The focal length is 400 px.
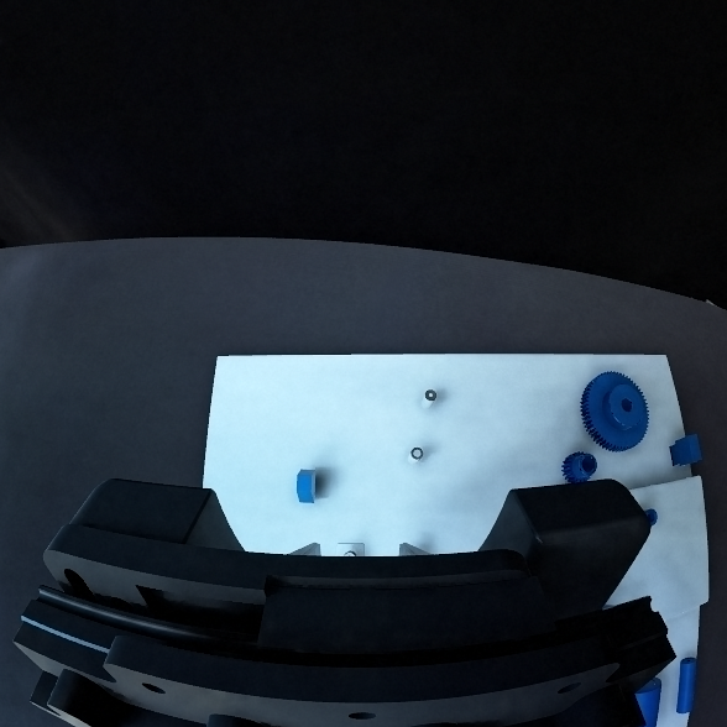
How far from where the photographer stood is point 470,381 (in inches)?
11.02

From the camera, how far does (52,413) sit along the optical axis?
0.894 ft

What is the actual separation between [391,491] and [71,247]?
41.5 centimetres

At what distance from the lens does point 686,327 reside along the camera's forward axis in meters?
0.309

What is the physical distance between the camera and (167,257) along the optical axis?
0.336m

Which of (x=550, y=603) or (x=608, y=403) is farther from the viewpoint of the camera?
(x=608, y=403)

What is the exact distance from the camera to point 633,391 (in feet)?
0.834

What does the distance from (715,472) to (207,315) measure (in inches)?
18.41

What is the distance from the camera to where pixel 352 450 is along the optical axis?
0.260 meters

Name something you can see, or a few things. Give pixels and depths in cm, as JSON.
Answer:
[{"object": "blue rectangular block", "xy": [686, 451], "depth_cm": 23.2}, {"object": "small blue gear", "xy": [574, 463], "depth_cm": 24.1}, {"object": "thin blue cylinder", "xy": [688, 670], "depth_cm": 16.8}]

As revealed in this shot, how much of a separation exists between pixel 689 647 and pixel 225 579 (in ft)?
1.238

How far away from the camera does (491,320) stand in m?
0.307

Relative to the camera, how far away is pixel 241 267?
32.9 centimetres

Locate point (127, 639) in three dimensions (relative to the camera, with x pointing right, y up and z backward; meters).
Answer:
(-0.022, -0.026, -0.027)

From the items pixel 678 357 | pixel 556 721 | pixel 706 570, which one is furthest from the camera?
pixel 678 357

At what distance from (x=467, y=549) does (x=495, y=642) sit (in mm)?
230

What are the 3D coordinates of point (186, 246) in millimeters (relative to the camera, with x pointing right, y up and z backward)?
(-167, 111, -341)

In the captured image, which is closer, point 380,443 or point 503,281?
point 380,443
